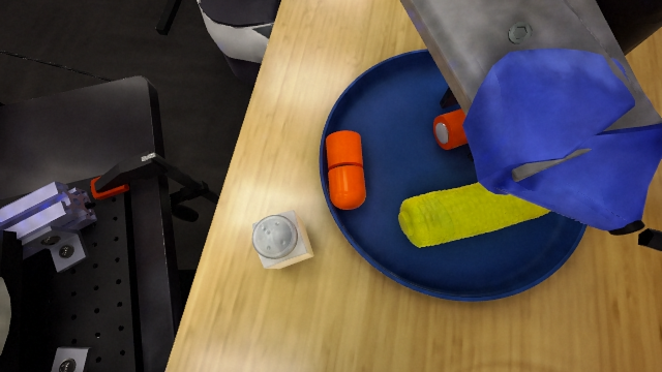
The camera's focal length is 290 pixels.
The white shaker at <282, 236> lies at roughly 19.5 centimeters from the camera.
From where the picture was taken, the surface at <560, 342> is about 23.5 centimeters away.
The depth of the surface at <571, 98> is 7.6 centimeters.
The z-distance from the camera to the surface at <27, 75> is 130.1 centimeters.
